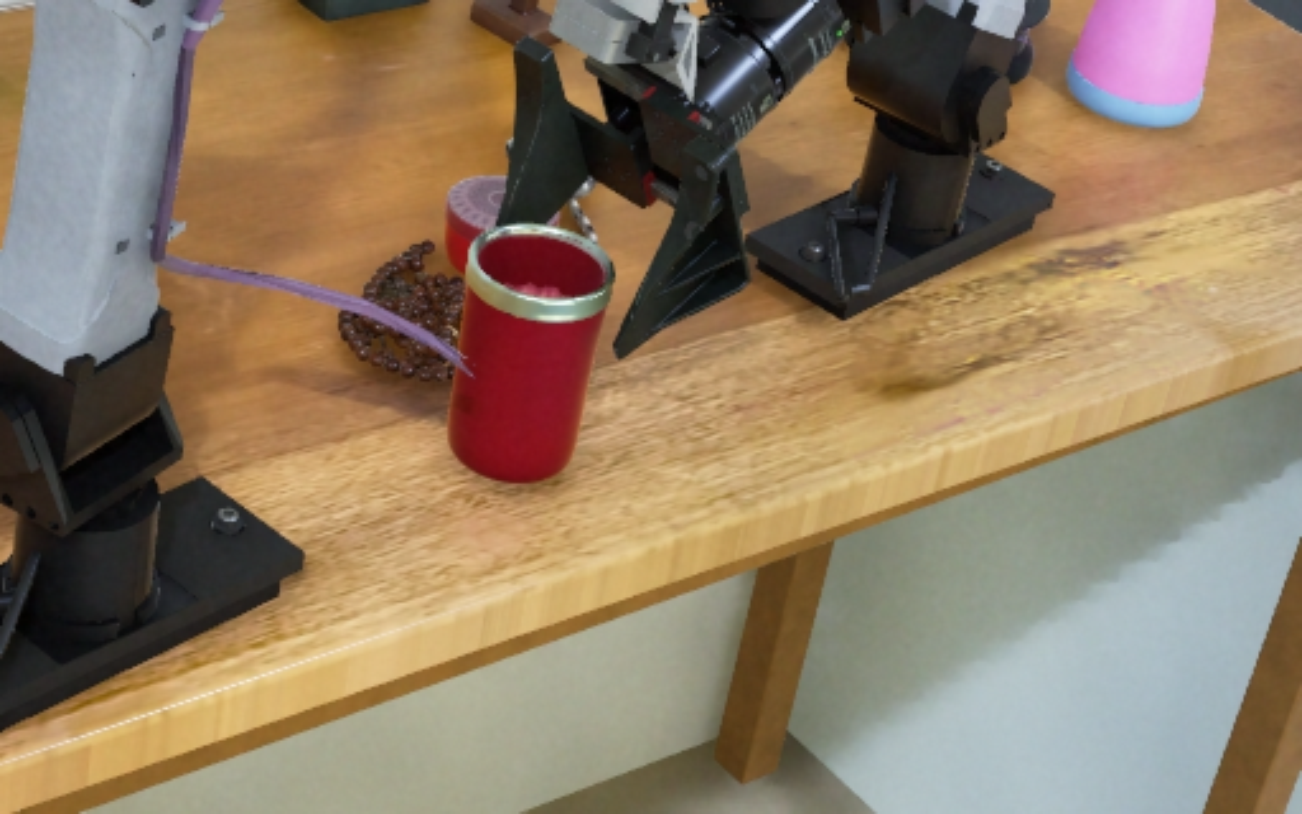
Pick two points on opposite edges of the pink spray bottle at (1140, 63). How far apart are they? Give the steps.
True size ≈ 9.1 cm
Opposite edges: (1068, 63), (1207, 63)
Size in pixels = 1207 - 1068 = 139 px
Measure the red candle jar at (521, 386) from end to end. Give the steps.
True size ≈ 13.1 cm
Opposite edges: (505, 483), (548, 226)
Size in pixels = √((548 - 505)² + (483 - 226)²) = 261 px
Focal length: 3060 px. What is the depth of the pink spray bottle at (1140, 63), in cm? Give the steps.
Depth = focal length × true size / size in pixels = 3060 × 9.1 / 139 = 200.3 cm
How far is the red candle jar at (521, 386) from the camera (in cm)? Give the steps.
Depth = focal length × true size / size in pixels = 3060 × 13.1 / 261 = 153.6 cm
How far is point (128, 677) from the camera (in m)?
1.380
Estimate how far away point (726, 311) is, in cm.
172.9
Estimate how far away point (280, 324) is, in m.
1.641
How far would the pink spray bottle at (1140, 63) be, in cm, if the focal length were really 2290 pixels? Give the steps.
Depth = focal length × true size / size in pixels = 2290 × 9.1 / 139 = 149.9 cm
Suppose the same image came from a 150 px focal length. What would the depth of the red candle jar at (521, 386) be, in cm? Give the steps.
Depth = focal length × true size / size in pixels = 150 × 13.1 / 261 = 7.5 cm
